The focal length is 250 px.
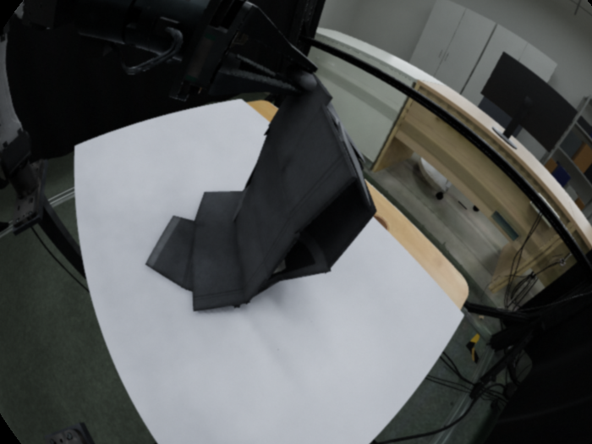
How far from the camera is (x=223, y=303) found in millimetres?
292

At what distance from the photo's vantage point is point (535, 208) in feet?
2.85

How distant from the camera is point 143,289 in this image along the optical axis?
29.1 cm

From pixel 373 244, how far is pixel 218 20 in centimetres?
40.5

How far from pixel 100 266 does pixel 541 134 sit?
181.0 centimetres

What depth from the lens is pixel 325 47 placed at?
1.16m

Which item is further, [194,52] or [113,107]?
[113,107]

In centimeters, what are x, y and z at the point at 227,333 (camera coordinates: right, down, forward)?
(-8.9, 14.2, 28.6)

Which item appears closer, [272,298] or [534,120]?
[272,298]

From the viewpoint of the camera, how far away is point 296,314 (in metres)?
0.32

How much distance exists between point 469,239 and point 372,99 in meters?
1.23

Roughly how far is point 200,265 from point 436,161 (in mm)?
1465

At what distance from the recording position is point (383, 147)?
5.149 feet

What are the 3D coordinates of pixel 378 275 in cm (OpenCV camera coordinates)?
(13.7, 8.9, 39.2)

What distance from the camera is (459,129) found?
818 mm

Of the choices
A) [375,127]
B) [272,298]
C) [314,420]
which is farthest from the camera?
[375,127]

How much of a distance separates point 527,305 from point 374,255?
120.8 centimetres

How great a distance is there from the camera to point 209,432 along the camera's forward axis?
20.1cm

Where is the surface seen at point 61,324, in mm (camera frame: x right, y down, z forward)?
(-989, 422, 642)

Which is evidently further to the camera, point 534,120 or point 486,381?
point 534,120

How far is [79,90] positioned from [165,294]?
4.228 feet

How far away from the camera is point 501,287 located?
1.18m

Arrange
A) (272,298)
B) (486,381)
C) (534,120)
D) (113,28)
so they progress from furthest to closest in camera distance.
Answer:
(534,120)
(486,381)
(272,298)
(113,28)
